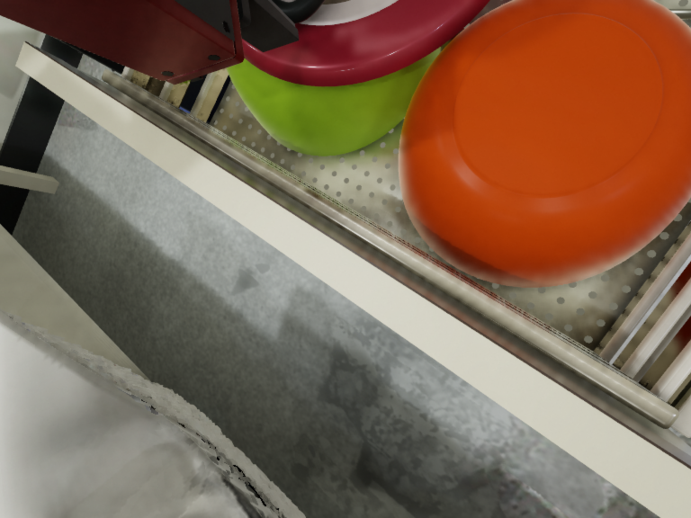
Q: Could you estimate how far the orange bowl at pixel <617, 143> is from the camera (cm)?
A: Approximately 18 centimetres
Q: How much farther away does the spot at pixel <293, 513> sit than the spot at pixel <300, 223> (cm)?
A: Approximately 38 centimetres
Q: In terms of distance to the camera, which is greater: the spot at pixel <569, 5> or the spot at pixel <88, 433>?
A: The spot at pixel <88, 433>
